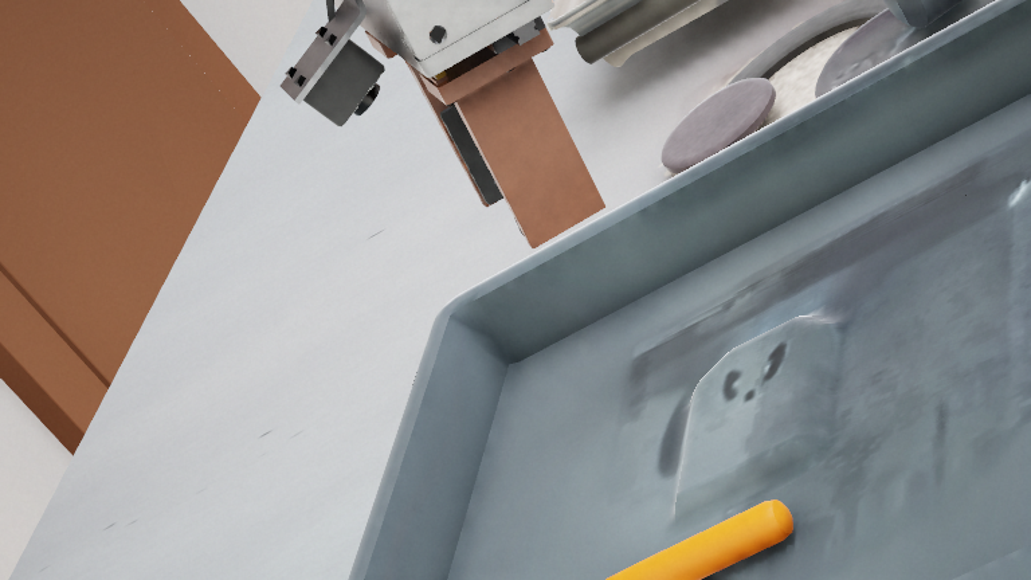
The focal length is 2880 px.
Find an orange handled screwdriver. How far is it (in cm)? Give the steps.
Position in the image: (700, 555)
Endpoints: (693, 535), (711, 574)
Span in pixels = √((711 − 693)² + (574 − 535)²) = 43 px
Physical span ≈ 1.2 cm
Depth = focal length × physical span / span in pixels = 2880 × 1.2 / 43 = 80.4 cm
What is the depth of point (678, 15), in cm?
132.7
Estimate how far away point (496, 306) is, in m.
1.05
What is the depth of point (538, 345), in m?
1.05
